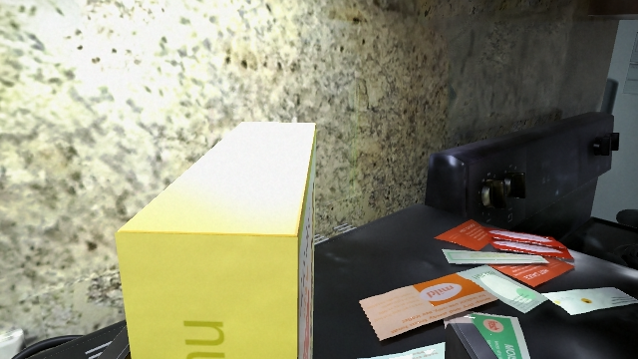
With the gripper as reference, the packet near column 409, row 303 sits to the right.
From the fingertips, the distance to pixel column 549, row 246 comes to 40.1 centimetres.
In its own frame, the gripper should go toward pixel column 613, row 347 by 21.2 centimetres to the right and 9.6 centimetres down.
In the left-right direction, pixel column 631, row 325 is displaced from the claw by 24.3 centimetres to the right.
Along the gripper's pointing direction, pixel column 613, row 347 lies ahead of the fingertips by 14.8 centimetres.
